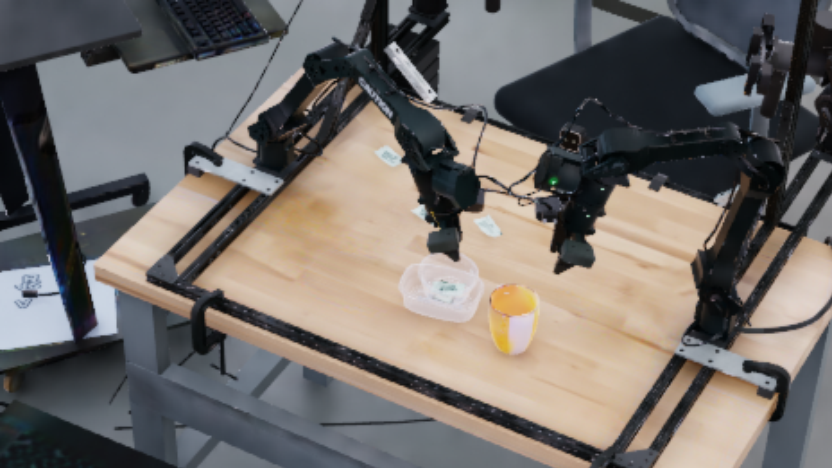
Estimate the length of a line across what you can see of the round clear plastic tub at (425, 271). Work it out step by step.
Actual size ~ 10.7 cm
Edge pixels: (419, 278), (478, 278)
Size in pixels = 478 - 419 = 59 px
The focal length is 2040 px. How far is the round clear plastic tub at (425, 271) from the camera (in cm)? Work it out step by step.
Depth = focal length * actual size / size in pixels = 2040 * 10.7 / 59 = 370.0 cm
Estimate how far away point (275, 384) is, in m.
4.712
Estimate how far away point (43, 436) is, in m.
3.792
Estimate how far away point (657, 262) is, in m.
3.795
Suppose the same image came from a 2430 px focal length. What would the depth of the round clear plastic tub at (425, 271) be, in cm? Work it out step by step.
Depth = focal length * actual size / size in pixels = 2430 * 10.7 / 59 = 440.7 cm
